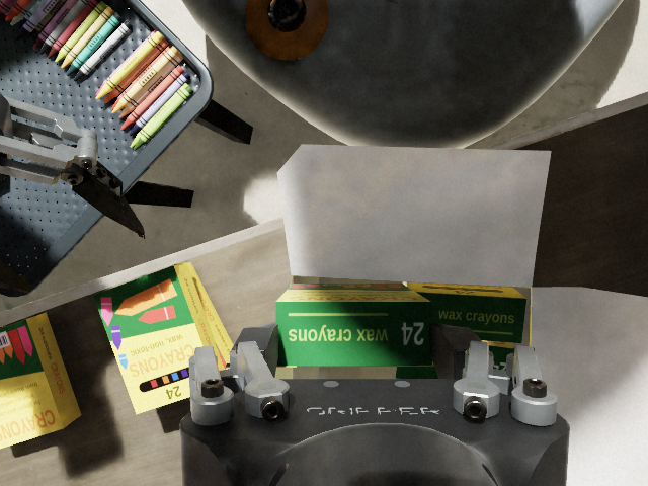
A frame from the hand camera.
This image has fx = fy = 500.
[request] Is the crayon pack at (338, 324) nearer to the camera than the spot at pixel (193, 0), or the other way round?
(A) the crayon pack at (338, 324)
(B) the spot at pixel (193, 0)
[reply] A
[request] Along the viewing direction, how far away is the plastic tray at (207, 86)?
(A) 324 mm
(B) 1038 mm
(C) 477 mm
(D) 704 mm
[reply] C
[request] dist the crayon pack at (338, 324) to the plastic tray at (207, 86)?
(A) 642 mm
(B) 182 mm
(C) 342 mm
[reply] C
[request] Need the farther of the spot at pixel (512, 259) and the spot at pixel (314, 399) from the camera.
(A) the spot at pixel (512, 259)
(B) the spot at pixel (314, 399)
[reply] A
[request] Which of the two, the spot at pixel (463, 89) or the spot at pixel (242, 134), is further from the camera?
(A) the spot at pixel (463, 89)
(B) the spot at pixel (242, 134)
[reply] B
